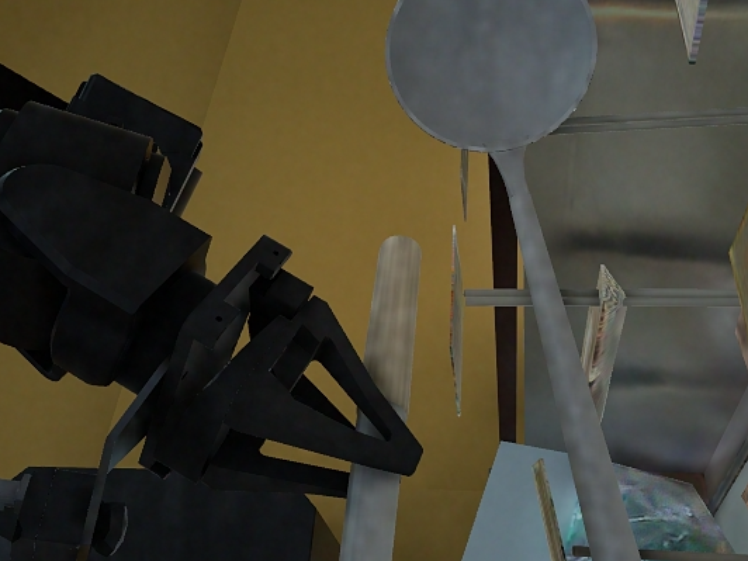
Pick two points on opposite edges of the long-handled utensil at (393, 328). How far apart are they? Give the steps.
Physical size ≈ 2.2 cm
Edges: (368, 326), (414, 330)
Apparent size = √((414 - 368)² + (330 - 326)²) = 46 px
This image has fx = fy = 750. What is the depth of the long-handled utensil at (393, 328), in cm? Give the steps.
Depth = focal length · physical size / apparent size = 750 · 2.2 / 46 = 35.9 cm
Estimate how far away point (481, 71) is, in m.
0.492
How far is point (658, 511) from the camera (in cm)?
101.4
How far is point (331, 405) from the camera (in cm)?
34.1
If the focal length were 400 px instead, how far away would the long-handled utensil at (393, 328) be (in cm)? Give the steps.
Depth = focal length · physical size / apparent size = 400 · 2.2 / 46 = 19.1 cm
